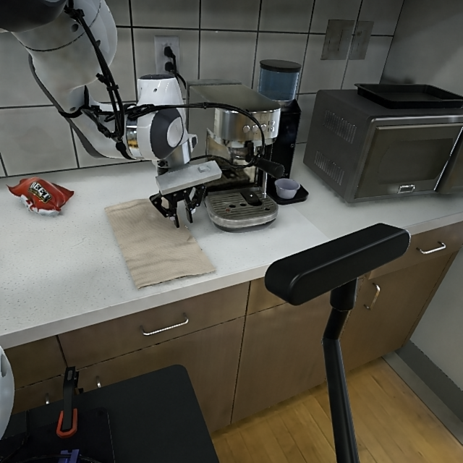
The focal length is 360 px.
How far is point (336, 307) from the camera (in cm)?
33.9
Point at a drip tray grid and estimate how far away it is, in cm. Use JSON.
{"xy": [228, 200], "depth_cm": 96.3}
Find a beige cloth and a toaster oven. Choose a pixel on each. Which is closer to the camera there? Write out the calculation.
Beige cloth: pixel (163, 254), depth: about 80.9 cm
Toaster oven: pixel (425, 157), depth: about 103.9 cm
Depths: 80.9 < 103.9
Closer: beige cloth
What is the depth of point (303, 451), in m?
1.30
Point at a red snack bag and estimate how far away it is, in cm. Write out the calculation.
Pixel: (32, 197)
Opposite edges: (30, 211), (43, 180)
Apparent size = sqrt((43 - 30)^2 + (211 - 180)^2) = 34 px
Actual size: about 8.5 cm
Depth = focal length * actual size / apparent size = 360 * 8.5 / 34 = 90.0 cm
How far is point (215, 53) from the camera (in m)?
1.13
